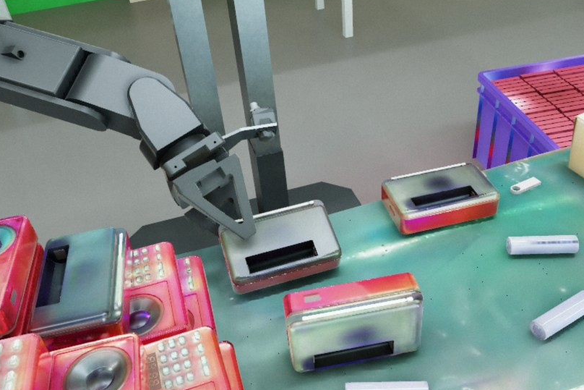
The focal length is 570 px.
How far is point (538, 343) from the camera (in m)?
0.495
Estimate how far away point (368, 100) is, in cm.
238.2
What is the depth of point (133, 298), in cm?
49.4
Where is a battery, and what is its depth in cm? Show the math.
Position in the image: (570, 240)
Edges: (506, 245), (578, 243)
Apparent size = sqrt((578 - 506)**2 + (245 - 243)**2) = 72 px
Real size ~ 6.8 cm
Distance = focal length * real size / apparent size = 570 * 6.8 / 72 = 53.8 cm
